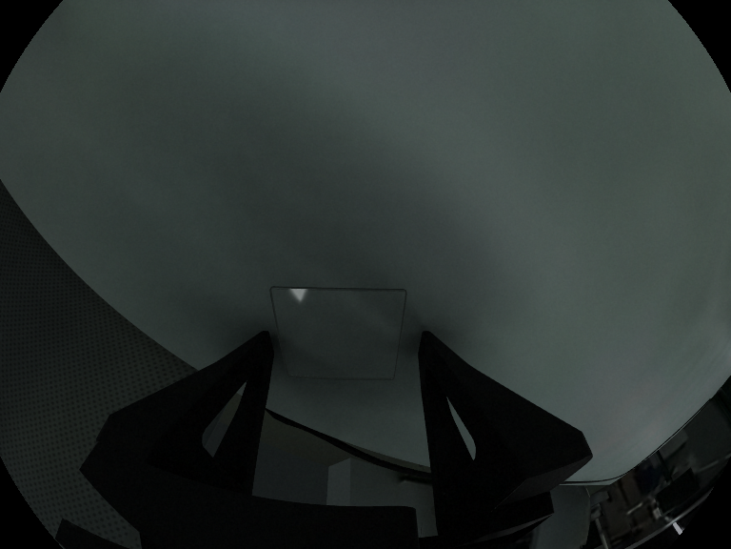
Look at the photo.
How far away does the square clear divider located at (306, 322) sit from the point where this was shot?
10.7 centimetres.
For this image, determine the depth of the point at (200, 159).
7.7 centimetres.
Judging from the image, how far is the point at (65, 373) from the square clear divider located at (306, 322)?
20.6 centimetres.
